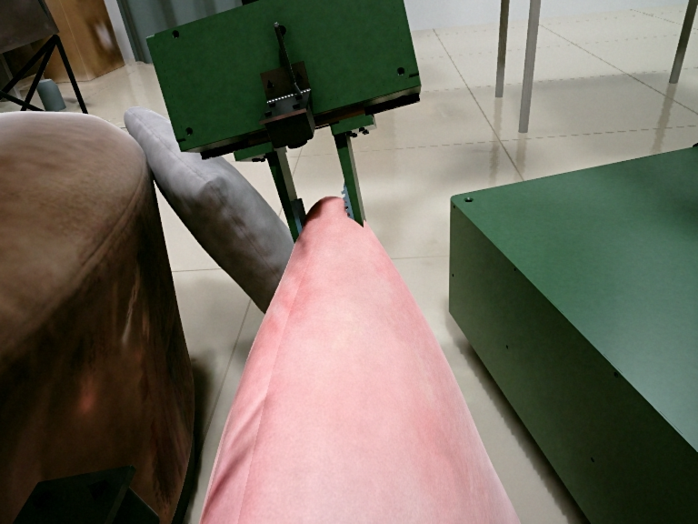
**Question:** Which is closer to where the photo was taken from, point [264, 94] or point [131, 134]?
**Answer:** Point [264, 94]

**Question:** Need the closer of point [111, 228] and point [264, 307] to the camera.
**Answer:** Point [111, 228]

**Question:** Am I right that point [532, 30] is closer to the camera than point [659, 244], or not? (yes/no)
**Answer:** No

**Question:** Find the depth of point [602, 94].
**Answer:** 1727 millimeters

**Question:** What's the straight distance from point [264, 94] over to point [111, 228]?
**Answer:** 190 millimeters

